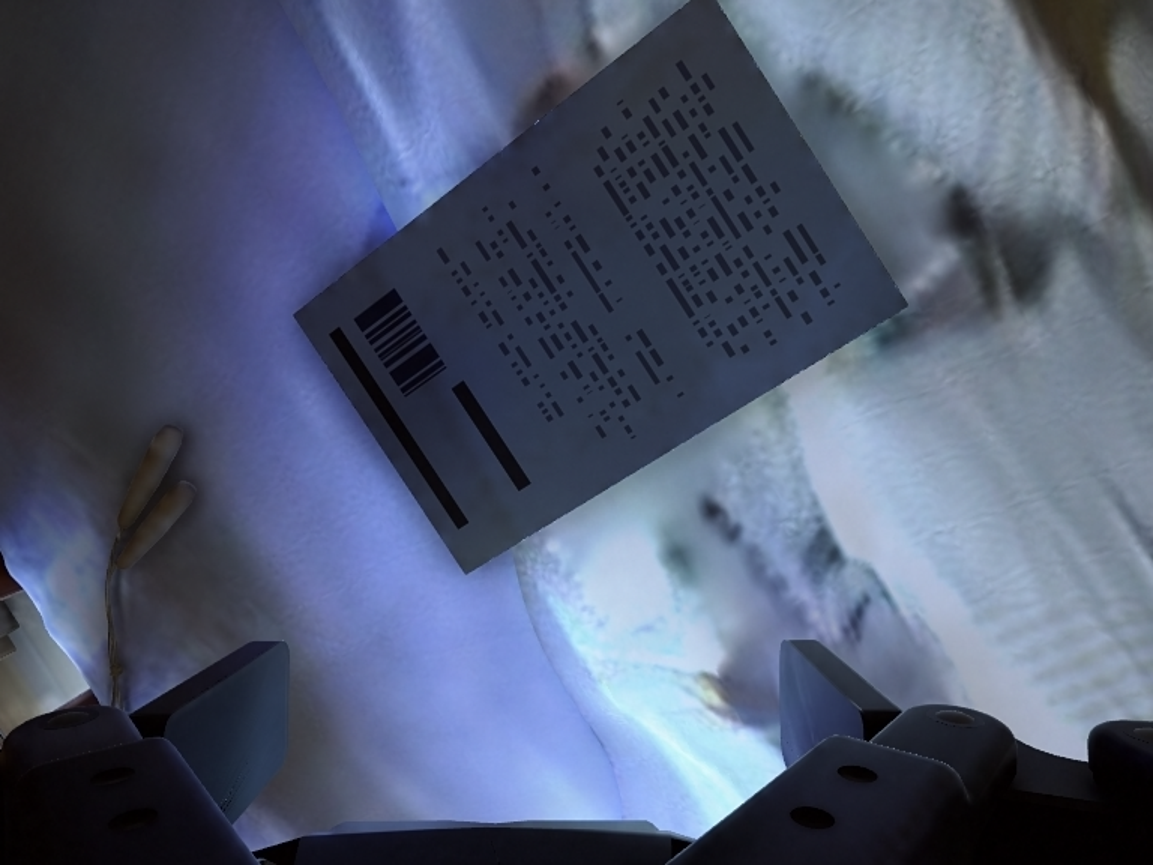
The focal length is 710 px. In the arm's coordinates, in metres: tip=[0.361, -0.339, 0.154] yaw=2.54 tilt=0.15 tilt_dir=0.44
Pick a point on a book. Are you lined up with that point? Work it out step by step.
Book: at (626, 232)
Where the gripper would land: (586, 502)
Offset right in the picture ≈ 0.017 m
Offset up in the picture ≈ 0.105 m
Picture right, in the arm's axes = (cos(yaw), sin(yaw)) = (cos(2.54), sin(2.54)) = (-0.824, 0.566)
Picture up, in the arm's axes = (-sin(yaw), cos(yaw)) = (-0.566, -0.824)
Move = offset right · picture right + offset up · picture up = 0.017 · (-0.824, 0.566) + 0.105 · (-0.566, -0.824) = (-0.073, -0.077) m
New position = tip + move = (0.361, -0.339) + (-0.073, -0.077) = (0.288, -0.416) m
Distance to move = √((-0.073)² + (-0.077)²) = 0.106 m
Lined up (within 0.02 m)? 0.106 ≥ 0.02, so no
